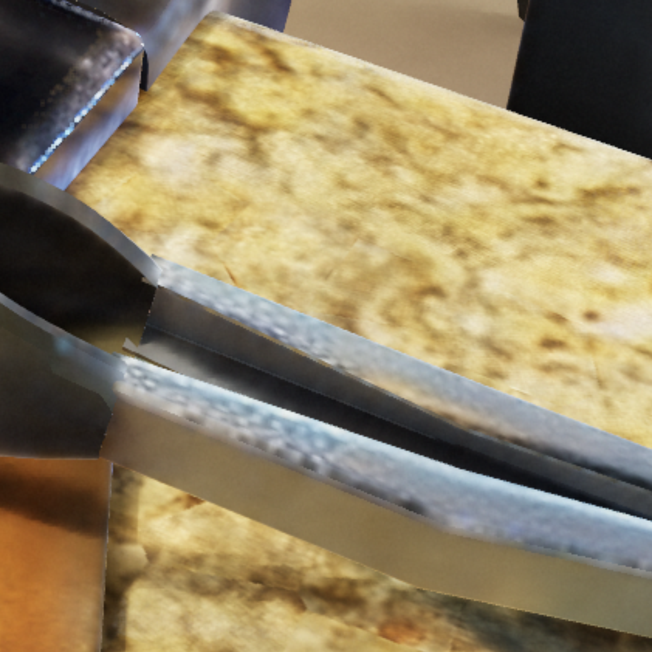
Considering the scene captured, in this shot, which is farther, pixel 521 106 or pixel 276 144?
pixel 521 106

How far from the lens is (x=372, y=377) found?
46.0 cm

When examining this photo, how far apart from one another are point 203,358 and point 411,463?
0.043 meters

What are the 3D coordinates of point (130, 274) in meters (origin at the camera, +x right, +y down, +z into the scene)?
(-0.030, -0.008, 0.467)

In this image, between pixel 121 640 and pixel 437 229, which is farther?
pixel 437 229

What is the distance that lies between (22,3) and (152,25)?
26 millimetres

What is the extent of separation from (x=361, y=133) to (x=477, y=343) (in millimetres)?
60

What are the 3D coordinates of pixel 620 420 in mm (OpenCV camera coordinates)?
(49, 16, 509)

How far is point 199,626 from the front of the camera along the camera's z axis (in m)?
0.460

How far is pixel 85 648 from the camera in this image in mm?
443

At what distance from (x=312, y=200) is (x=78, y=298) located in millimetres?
81

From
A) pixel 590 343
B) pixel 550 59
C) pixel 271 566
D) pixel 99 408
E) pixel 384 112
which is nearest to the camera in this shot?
pixel 99 408

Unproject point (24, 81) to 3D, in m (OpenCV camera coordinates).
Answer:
(-0.053, -0.043, 0.532)

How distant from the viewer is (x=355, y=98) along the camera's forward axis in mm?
569

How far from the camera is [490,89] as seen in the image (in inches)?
81.70

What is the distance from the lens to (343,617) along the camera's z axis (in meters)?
0.466

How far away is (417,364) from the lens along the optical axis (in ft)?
1.523

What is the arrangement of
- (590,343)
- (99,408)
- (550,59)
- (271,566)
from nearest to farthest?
(99,408) < (271,566) < (590,343) < (550,59)

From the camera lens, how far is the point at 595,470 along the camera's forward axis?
0.459 metres

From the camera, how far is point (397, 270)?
0.532 m

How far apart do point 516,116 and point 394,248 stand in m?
0.051

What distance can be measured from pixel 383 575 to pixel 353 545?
0.022m

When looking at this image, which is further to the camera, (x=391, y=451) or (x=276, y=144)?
(x=276, y=144)
